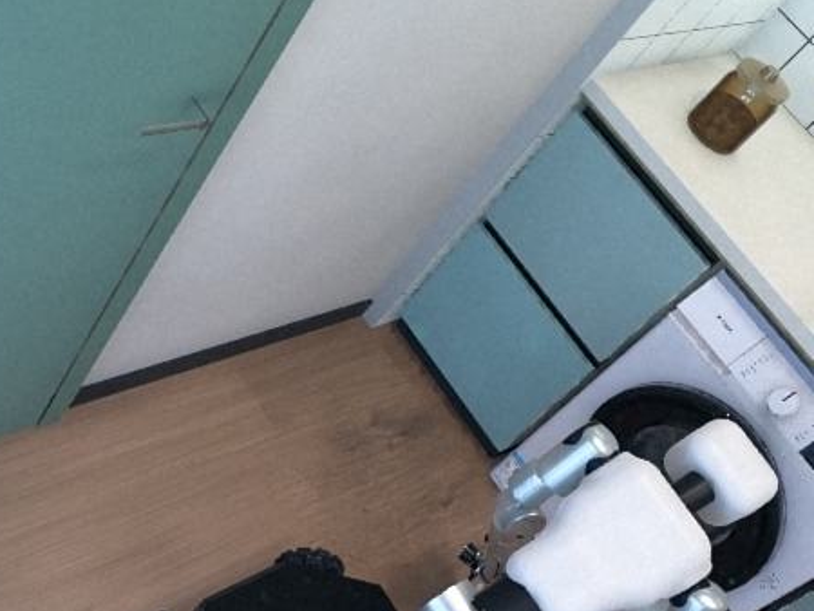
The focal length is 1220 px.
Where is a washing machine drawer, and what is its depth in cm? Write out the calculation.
Position in the image: (702, 311)
Endpoints: (696, 291), (746, 352)
Size in the image = sqrt((746 - 696)^2 + (352 - 291)^2) = 79 px
Actual size ≈ 16.0 cm
Depth = focal length * actual size / size in the image = 1220 * 16.0 / 79 = 247.1 cm
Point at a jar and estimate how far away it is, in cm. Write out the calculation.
Position in the image: (751, 80)
Endpoints: (716, 83), (759, 126)
Size in the image = sqrt((759 - 716)^2 + (126 - 83)^2) = 61 px
Actual size ≈ 12.8 cm
Depth = focal length * actual size / size in the image = 1220 * 12.8 / 61 = 256.0 cm
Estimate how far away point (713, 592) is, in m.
2.174
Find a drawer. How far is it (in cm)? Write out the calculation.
Position in the image: (603, 275)
Endpoints: (528, 164), (656, 314)
Size in the image = sqrt((656 - 528)^2 + (314 - 164)^2) = 197 px
Actual size ≈ 44.7 cm
Depth = focal length * actual size / size in the image = 1220 * 44.7 / 197 = 276.8 cm
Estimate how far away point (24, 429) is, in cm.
258.1
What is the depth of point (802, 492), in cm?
246.4
